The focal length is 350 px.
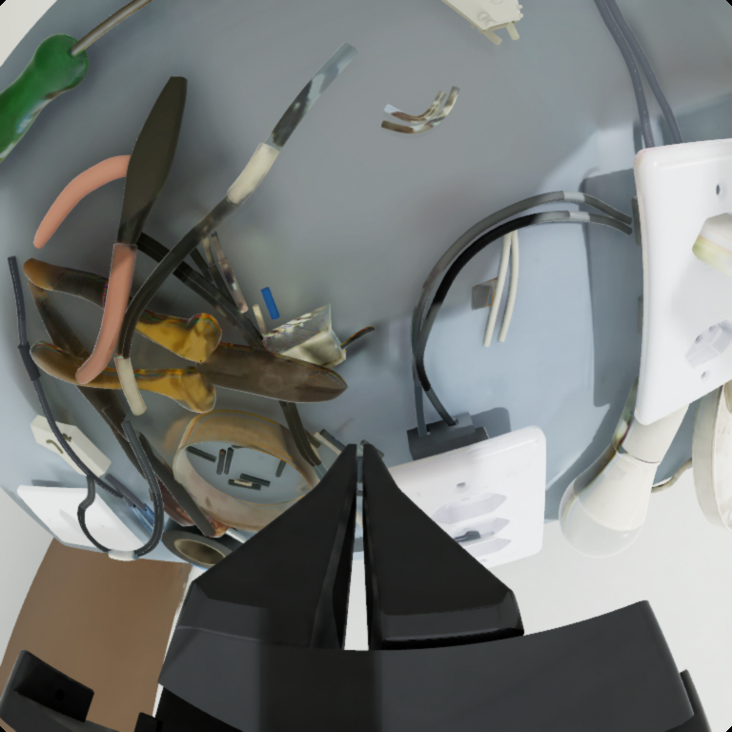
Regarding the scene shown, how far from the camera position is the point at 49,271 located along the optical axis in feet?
0.358

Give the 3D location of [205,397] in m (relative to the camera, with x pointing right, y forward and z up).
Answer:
(-0.065, 0.132, -0.013)

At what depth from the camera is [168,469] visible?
164 millimetres

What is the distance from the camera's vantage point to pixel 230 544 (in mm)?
212

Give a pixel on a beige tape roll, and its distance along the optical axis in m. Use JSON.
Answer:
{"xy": [233, 509], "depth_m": 0.197}

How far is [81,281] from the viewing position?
109 millimetres

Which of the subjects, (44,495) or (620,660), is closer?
(620,660)

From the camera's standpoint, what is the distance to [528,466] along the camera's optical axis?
0.430ft

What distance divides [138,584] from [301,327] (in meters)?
0.965

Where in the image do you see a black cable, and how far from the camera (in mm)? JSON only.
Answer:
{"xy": [156, 533], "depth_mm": 137}

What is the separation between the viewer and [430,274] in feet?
0.407

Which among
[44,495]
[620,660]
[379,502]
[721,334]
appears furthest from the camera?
[44,495]

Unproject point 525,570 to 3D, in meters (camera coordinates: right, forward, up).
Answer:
(0.208, 0.375, -0.266)

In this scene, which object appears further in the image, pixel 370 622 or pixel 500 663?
pixel 370 622

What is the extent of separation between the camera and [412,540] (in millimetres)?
55

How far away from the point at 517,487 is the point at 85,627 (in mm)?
1145

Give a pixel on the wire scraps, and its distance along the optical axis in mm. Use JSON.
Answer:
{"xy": [396, 127], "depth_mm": 95}

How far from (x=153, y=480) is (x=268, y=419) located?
6.2cm

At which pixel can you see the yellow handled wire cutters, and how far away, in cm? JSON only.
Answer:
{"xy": [238, 369], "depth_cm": 12.8}

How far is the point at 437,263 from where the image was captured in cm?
12.2

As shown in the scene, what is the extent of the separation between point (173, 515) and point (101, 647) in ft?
2.888

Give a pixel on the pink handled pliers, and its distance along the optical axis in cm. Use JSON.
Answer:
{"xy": [156, 170], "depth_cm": 9.3}
